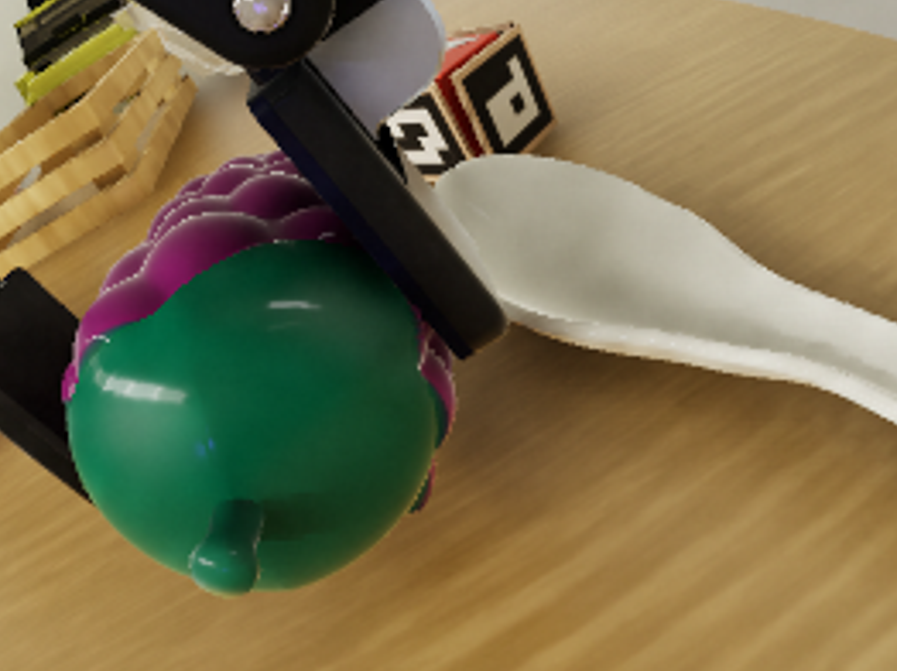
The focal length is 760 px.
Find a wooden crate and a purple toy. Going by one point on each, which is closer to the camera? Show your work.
Wooden crate: at (111, 169), depth ≈ 29.2 cm
Purple toy: at (237, 371), depth ≈ 6.6 cm
Comparison: 6.6 < 29.2
Closer to the camera: purple toy
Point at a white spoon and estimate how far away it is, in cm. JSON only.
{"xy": [614, 296], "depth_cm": 12.7}
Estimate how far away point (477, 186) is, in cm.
14.1
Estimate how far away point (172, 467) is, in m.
0.068
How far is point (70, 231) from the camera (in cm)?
30.6
